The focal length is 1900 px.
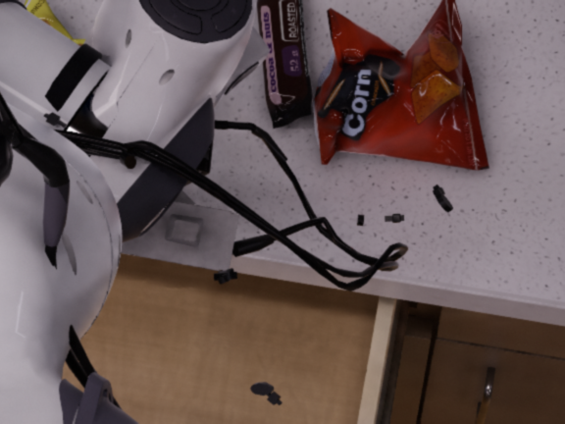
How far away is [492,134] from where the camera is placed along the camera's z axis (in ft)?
4.78

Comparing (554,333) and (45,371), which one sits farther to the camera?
(554,333)

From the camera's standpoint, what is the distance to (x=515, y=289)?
1.41 meters

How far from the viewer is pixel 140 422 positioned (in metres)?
1.53

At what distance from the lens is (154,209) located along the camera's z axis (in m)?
1.06

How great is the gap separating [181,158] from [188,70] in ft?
0.17

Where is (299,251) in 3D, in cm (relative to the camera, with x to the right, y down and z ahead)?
(1.0, 2.2, 106.9)

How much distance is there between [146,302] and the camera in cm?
156.9

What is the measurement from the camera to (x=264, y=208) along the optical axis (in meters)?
1.43

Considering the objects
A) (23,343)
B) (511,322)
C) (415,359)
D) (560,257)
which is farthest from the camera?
(415,359)

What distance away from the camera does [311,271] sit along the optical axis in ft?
4.67

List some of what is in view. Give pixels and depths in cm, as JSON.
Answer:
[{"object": "red packet", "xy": [400, 97], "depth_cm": 140.4}]

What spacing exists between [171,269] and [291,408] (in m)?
0.16

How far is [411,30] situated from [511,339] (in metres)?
0.28

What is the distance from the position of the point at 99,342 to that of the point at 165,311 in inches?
2.34

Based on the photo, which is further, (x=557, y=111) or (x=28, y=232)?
(x=557, y=111)

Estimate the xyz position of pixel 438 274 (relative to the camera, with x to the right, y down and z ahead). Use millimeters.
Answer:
(117, 46, 1412)

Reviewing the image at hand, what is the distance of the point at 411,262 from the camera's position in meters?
1.42
